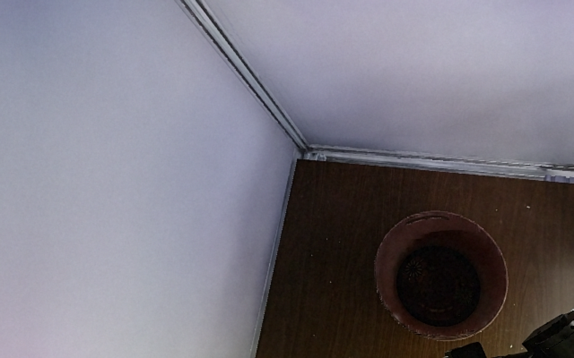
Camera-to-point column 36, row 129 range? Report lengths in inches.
18.7

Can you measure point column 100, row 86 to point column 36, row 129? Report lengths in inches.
4.3

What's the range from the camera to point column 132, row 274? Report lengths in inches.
25.5

